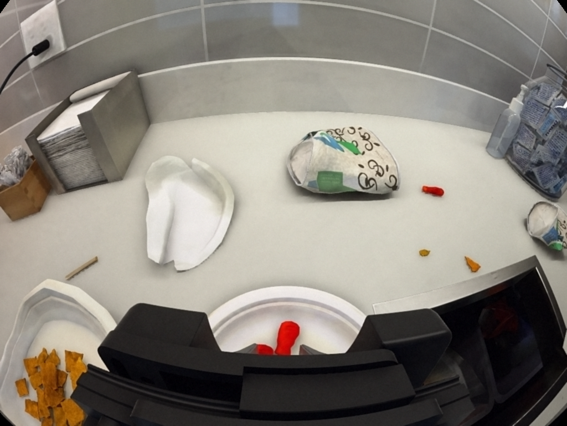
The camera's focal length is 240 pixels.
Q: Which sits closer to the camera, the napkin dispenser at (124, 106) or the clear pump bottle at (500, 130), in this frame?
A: napkin dispenser
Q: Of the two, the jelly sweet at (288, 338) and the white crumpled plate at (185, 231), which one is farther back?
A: white crumpled plate
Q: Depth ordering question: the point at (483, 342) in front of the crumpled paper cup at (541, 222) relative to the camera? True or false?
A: False.
